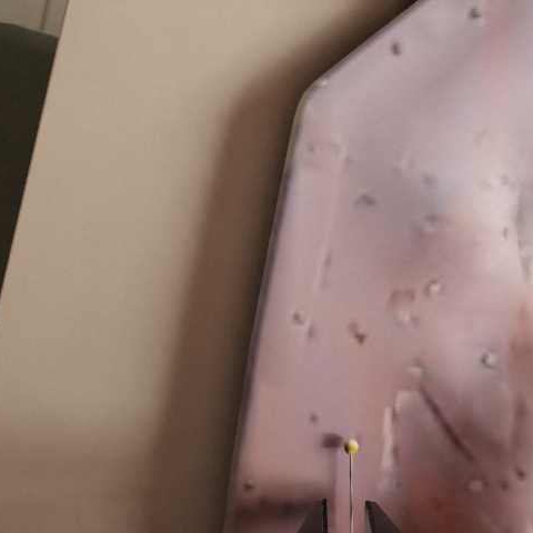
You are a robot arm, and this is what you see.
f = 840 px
How big a vertical shift, in the end effector's frame, aims the gripper at the point at x=443, y=187?
a. down 7.4 cm
b. up 7.4 cm
=> b
What lateral offset do the fingertips have to make up to be aligned with the point at x=164, y=485?
a. right 4.8 cm
b. left 4.8 cm
=> b
Do you know how far the fingertips are from the point at x=484, y=110?
a. 3.1 cm
b. 9.6 cm
c. 5.5 cm
=> b
Along the gripper's pointing direction, how far is the fingertip plane from the point at x=443, y=187?
=> 0.7 cm.
Looking at the image, how far left or right of the fingertips is the point at x=443, y=187?
a. right 2.1 cm
b. left 2.1 cm
=> a
